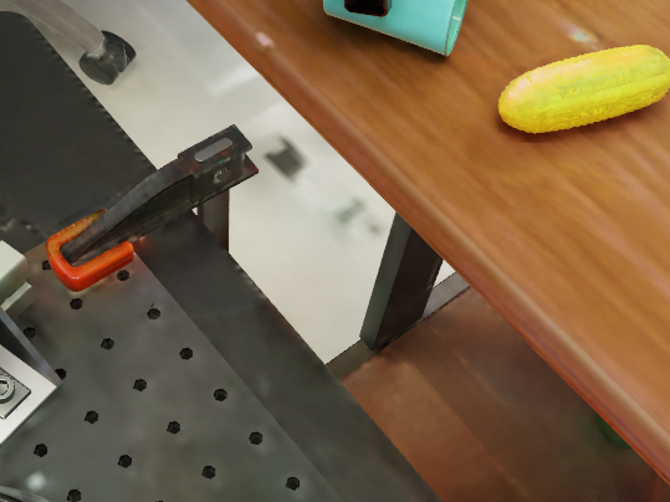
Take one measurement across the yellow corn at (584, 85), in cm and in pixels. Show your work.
Physical span: about 3.2 cm
Opposite edges: (577, 57), (593, 121)
Span in the image = sqrt((593 - 577)^2 + (121 - 57)^2) = 66 px
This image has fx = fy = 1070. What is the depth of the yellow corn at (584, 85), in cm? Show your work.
Distance from the camera = focal length * physical span / span in the image = 1070 * 3.2 / 66 = 51.9 cm
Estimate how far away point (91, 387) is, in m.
0.468
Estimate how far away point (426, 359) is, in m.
1.232
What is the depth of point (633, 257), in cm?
48.4
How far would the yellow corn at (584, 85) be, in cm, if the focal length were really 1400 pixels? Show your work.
Distance from the camera = focal length * physical span / span in the image = 1400 * 3.2 / 66 = 67.9 cm
